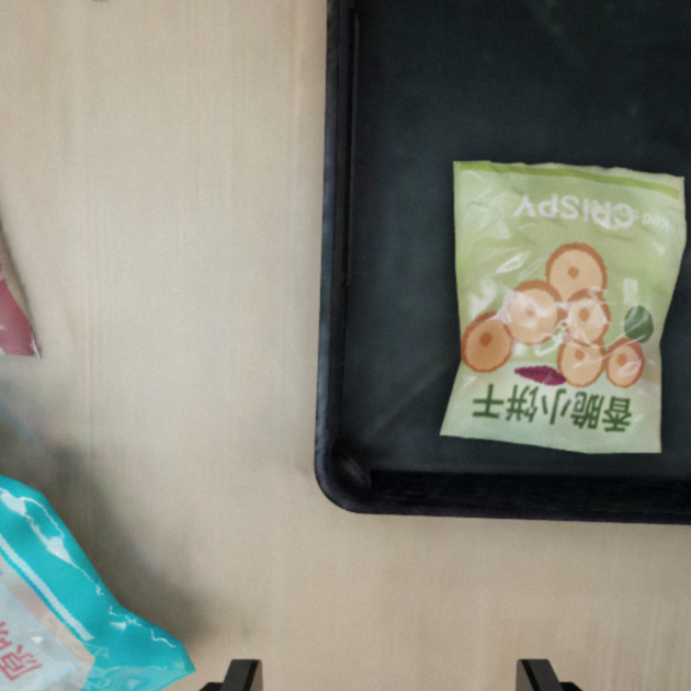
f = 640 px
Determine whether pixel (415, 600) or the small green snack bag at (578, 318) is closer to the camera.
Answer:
the small green snack bag at (578, 318)
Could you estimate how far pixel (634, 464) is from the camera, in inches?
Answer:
around 10.8 inches
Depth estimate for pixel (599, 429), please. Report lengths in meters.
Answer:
around 0.254 meters
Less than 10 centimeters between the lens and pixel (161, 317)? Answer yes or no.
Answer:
no
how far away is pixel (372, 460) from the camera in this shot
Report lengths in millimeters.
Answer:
around 278 millimeters
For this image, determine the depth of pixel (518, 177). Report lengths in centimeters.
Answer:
around 25.0 centimeters
